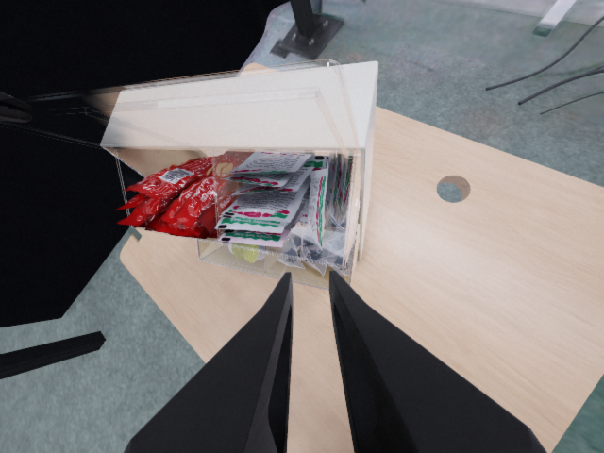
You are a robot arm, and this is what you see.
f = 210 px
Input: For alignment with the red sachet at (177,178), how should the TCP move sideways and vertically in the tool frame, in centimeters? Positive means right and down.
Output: [-14, -1]
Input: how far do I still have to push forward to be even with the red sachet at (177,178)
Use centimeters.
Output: 15
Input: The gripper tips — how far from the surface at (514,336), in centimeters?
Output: 36
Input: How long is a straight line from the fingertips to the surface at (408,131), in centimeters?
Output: 39
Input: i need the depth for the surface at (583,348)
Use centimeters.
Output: 26
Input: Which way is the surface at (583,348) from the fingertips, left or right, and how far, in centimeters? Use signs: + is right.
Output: 35
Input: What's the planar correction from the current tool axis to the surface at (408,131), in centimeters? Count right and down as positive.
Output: [19, -4]
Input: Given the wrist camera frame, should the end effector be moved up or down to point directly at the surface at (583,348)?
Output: down
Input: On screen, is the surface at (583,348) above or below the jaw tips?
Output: below
